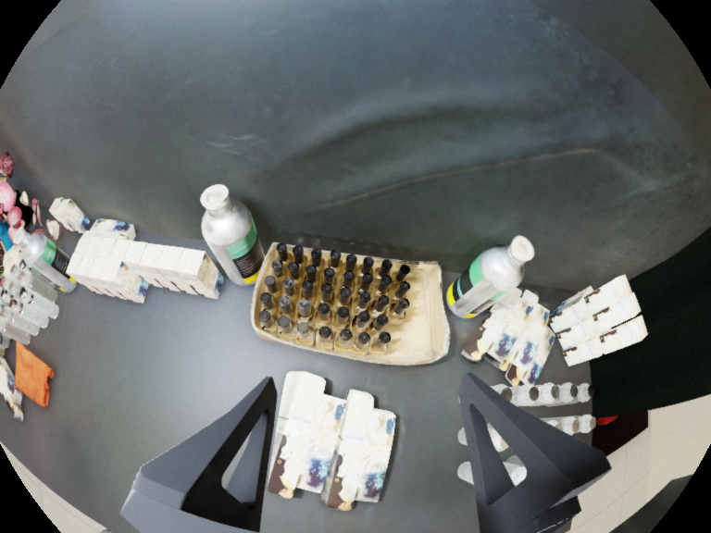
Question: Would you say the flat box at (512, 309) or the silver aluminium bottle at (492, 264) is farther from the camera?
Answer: the flat box

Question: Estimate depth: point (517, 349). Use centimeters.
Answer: 40.2 cm

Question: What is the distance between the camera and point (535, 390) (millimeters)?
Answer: 284 mm

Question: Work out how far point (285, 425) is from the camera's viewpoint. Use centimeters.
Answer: 30.8 cm

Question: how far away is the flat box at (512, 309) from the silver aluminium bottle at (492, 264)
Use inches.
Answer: 6.3 in

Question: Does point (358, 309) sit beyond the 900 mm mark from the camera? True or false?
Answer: false

